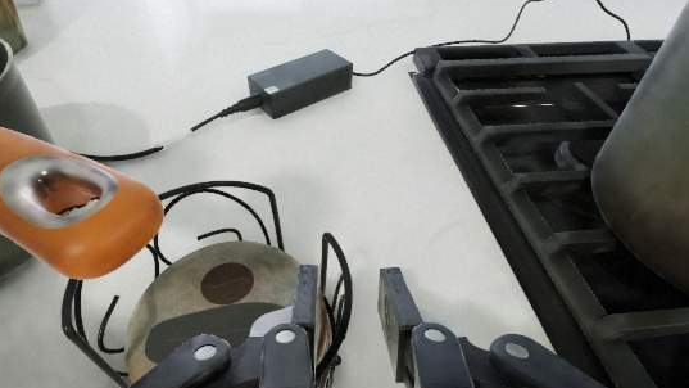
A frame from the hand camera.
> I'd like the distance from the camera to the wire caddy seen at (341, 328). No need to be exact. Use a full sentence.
Measured from the camera, the wire caddy seen at (341, 328) is 0.13 meters away.
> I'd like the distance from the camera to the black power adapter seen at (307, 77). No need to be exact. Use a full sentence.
Measured from the camera, the black power adapter seen at (307, 77) is 0.38 meters away.
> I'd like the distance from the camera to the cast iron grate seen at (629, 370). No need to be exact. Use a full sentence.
Measured from the camera, the cast iron grate seen at (629, 370) is 0.19 meters away.
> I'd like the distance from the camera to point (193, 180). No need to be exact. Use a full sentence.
Measured from the camera, point (193, 180) is 0.30 meters away.
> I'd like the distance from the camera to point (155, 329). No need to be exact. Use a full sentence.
Measured from the camera, point (155, 329) is 0.17 meters away.
